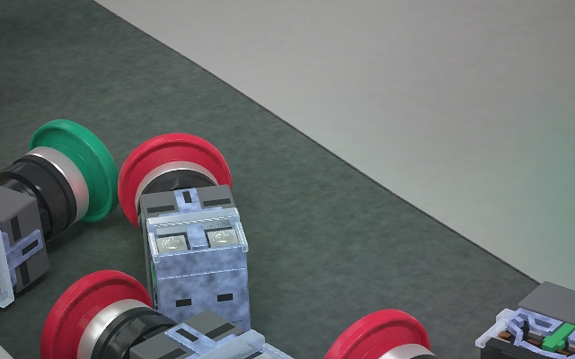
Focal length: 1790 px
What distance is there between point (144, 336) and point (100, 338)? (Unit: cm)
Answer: 1.4
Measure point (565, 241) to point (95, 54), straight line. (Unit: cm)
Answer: 137.8
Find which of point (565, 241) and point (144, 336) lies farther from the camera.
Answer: point (565, 241)
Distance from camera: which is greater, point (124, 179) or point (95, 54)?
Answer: point (95, 54)
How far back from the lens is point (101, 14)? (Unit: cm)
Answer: 80.8
